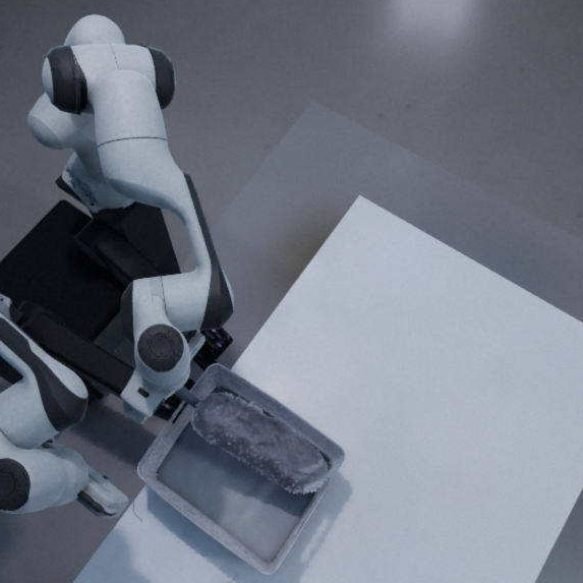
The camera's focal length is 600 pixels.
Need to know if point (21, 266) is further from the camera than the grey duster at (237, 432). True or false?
true

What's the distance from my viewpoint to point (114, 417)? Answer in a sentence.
Point (114, 417) sits 205 cm from the camera.

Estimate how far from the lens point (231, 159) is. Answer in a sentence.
From the lens, point (231, 159) is about 251 cm away.

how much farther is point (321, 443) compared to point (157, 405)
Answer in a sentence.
The extra depth of point (321, 443) over point (157, 405) is 25 cm.

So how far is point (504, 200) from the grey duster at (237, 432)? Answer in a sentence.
Going straight from point (504, 200) to the grey duster at (237, 432) covers 177 cm.

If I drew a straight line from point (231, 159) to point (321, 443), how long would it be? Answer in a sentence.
The 3D distance between point (231, 159) and point (321, 443) comes to 157 cm.

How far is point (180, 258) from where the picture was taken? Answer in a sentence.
The camera depth at point (180, 258) is 231 cm.

